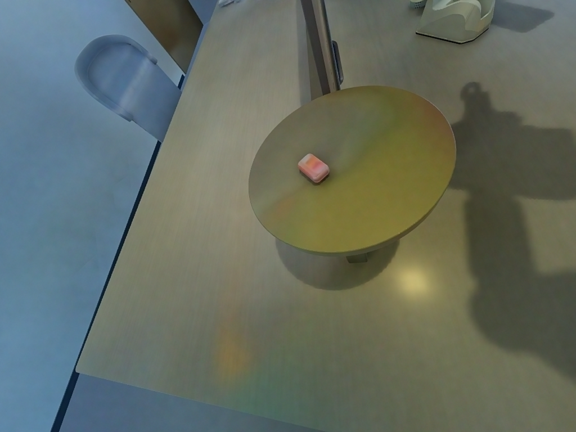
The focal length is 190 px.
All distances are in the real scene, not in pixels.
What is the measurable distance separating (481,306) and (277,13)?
3.508 feet

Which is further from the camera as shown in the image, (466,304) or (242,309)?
(242,309)

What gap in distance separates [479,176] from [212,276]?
18.03 inches

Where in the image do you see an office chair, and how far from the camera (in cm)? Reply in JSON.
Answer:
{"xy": [106, 64], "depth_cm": 91.9}

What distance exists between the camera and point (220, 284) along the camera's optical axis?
359 mm

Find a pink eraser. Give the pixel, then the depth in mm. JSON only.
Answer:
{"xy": [316, 171], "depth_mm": 171}

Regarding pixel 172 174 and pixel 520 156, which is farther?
pixel 172 174

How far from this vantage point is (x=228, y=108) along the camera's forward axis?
60.6 centimetres

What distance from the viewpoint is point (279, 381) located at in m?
0.26

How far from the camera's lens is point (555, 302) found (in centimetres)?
19.6

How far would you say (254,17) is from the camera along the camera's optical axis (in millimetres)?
825

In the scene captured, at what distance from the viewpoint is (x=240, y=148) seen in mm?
499

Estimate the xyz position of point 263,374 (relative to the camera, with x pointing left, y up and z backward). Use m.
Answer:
(0.034, -0.223, -0.272)

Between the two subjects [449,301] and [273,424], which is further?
[273,424]

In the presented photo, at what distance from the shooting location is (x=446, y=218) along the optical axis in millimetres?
262

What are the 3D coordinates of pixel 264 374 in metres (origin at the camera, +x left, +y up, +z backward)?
(0.033, -0.223, -0.271)

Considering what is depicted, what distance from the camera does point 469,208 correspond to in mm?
257

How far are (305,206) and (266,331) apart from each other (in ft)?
0.74

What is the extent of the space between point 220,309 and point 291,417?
17.8cm
